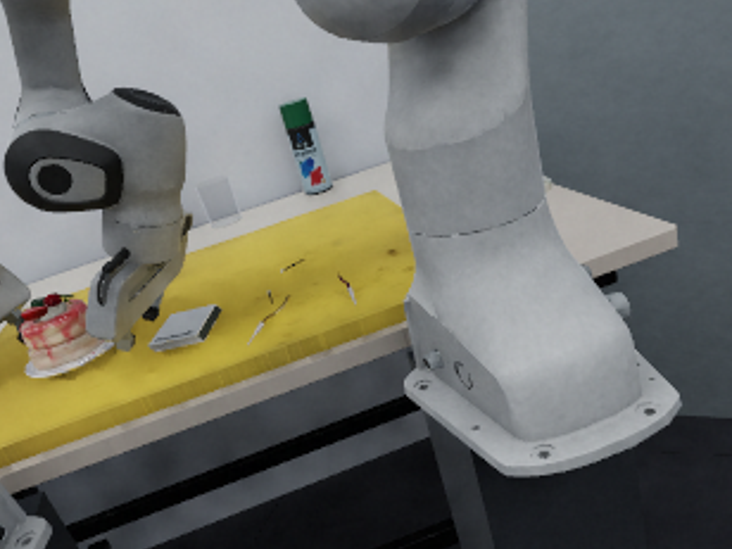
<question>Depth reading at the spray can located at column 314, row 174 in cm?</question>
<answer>134cm</answer>
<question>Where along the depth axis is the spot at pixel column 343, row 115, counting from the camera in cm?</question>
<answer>140cm</answer>
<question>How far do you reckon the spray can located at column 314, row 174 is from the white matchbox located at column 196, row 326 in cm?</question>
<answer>65cm</answer>
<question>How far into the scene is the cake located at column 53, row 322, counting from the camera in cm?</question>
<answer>74cm</answer>
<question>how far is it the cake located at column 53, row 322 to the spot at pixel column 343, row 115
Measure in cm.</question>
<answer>85cm</answer>
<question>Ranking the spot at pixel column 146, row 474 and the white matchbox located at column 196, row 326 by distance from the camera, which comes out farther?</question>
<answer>the spot at pixel column 146, row 474</answer>
